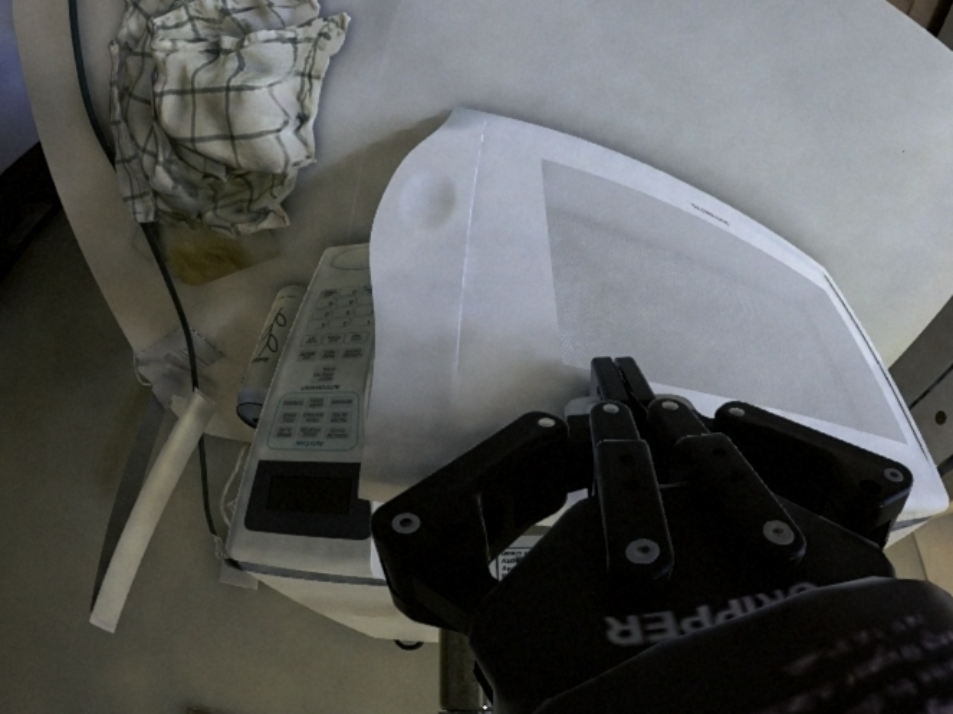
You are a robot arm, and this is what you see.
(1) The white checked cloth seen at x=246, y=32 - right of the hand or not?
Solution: no
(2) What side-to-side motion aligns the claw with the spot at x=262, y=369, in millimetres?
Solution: 271 mm to the left
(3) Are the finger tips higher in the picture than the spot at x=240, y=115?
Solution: no
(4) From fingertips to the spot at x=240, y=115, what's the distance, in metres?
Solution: 0.318 m
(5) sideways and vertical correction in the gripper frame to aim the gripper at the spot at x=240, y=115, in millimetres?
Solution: 238 mm to the left, 135 mm up
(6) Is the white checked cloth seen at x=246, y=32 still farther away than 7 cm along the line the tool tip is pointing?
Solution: yes
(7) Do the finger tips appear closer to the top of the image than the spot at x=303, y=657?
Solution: yes
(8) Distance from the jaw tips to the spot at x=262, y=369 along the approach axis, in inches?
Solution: 7.8 in
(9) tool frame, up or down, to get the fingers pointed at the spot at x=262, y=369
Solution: down
